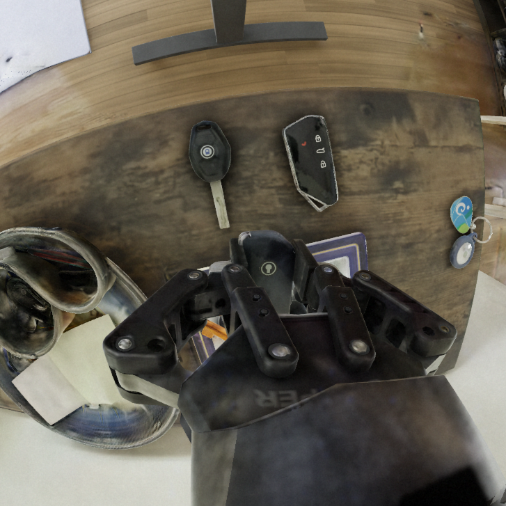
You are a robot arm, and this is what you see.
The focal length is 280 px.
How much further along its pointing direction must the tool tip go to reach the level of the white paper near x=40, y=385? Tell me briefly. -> Roughly 2.6cm ahead of the tips.
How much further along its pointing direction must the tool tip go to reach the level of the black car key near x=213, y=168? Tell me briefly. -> Roughly 6.4cm ahead of the tips.
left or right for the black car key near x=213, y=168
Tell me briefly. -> The black car key near x=213, y=168? left.
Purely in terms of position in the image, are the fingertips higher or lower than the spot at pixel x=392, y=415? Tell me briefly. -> In the image, the fingertips appear higher than the spot at pixel x=392, y=415.
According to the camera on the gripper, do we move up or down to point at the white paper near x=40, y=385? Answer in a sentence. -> Head down to aim at the white paper near x=40, y=385.
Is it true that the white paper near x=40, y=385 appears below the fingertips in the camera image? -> Yes.
